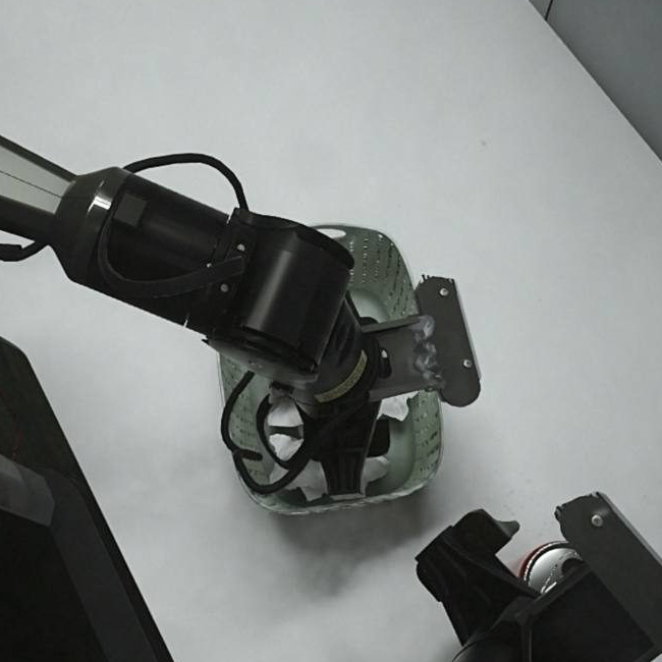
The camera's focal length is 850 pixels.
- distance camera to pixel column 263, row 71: 0.821 m.
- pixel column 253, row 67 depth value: 0.823 m.
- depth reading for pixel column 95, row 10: 0.853 m.
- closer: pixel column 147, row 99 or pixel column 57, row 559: Pixel column 147, row 99.
